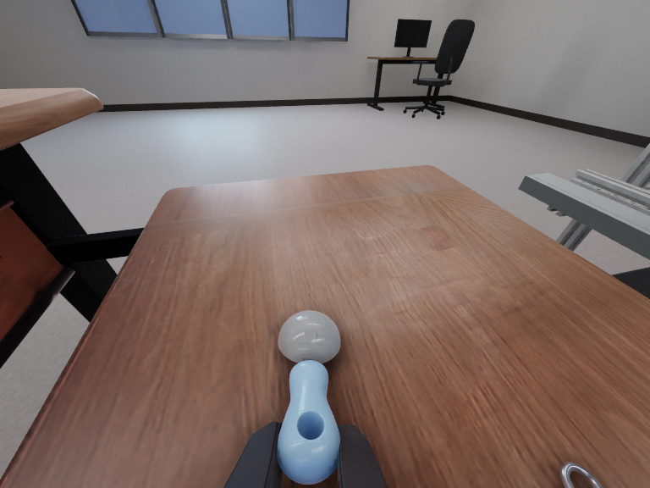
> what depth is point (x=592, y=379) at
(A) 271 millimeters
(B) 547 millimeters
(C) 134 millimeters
(C) 134 millimeters
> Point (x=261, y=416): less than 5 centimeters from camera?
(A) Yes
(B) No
(B) No
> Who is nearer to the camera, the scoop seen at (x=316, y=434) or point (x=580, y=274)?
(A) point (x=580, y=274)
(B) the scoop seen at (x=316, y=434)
(B) the scoop seen at (x=316, y=434)
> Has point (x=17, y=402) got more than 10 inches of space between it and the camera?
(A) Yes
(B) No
(A) Yes
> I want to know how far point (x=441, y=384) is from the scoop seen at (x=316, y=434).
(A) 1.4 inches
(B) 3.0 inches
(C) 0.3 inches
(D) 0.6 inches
(B) 3.0 inches
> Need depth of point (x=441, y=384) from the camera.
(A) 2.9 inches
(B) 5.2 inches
(B) 5.2 inches
